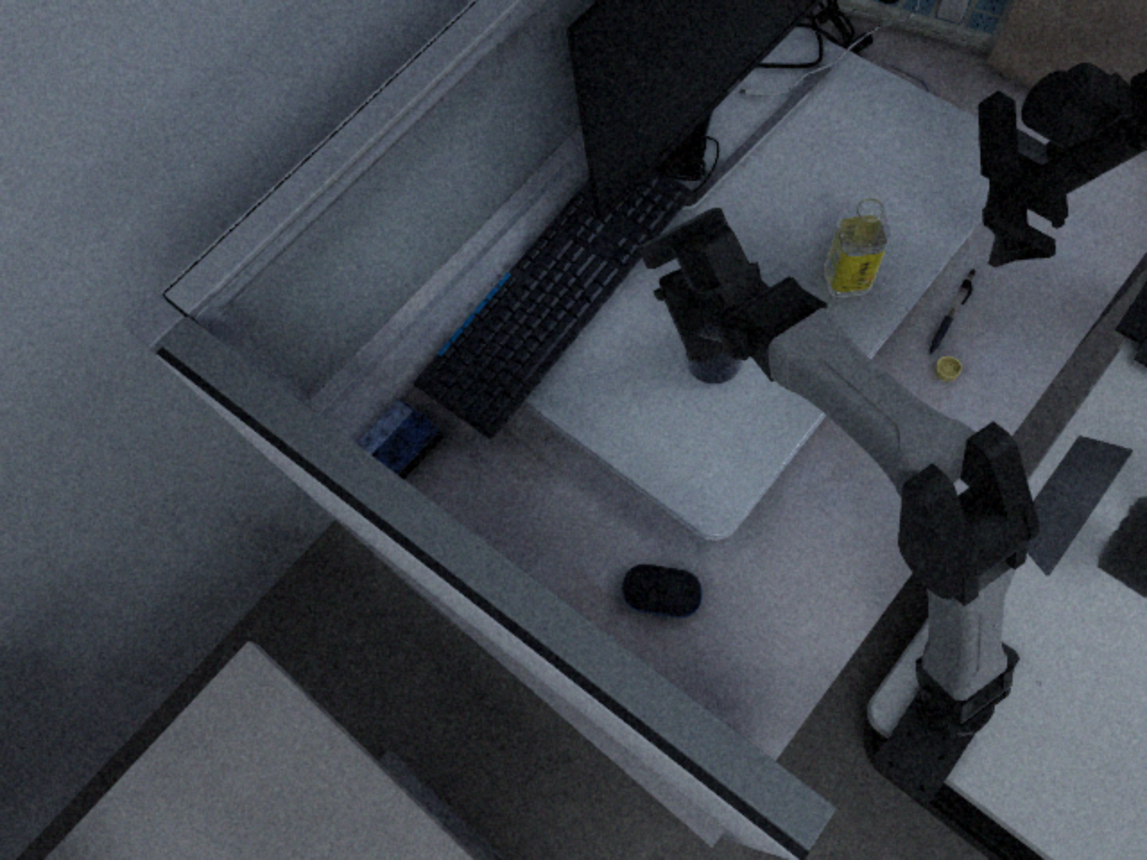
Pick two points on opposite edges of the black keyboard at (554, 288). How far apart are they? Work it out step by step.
Actual span: about 12.9 cm
Edges: (519, 259), (591, 319)
Apparent span = sqrt((591 - 519)^2 + (319 - 259)^2) = 94 px
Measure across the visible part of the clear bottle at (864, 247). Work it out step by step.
Actual span: about 6.3 cm
Edges: (833, 238), (885, 254)
Apparent span = sqrt((885 - 833)^2 + (254 - 238)^2) = 54 px
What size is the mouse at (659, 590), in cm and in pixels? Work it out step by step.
Actual span: about 9.5 cm
Edges: (622, 584), (702, 598)
Apparent span = sqrt((702 - 622)^2 + (598 - 584)^2) = 81 px
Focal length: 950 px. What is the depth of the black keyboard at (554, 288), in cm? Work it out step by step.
Depth = focal length * actual span / apparent span = 950 * 12.9 / 94 = 130.4 cm
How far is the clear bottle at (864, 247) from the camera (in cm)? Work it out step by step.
Depth = focal length * actual span / apparent span = 950 * 6.3 / 54 = 110.8 cm
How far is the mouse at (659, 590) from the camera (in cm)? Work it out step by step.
Depth = focal length * actual span / apparent span = 950 * 9.5 / 81 = 111.4 cm
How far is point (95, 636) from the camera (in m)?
1.589
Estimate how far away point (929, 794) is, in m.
1.026
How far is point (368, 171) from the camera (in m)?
0.935
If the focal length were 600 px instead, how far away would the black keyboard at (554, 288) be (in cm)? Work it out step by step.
Depth = focal length * actual span / apparent span = 600 * 12.9 / 94 = 82.3 cm
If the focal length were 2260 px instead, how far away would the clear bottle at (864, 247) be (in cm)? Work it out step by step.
Depth = focal length * actual span / apparent span = 2260 * 6.3 / 54 = 263.7 cm
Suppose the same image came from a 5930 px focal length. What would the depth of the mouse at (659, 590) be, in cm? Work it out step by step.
Depth = focal length * actual span / apparent span = 5930 * 9.5 / 81 = 695.5 cm
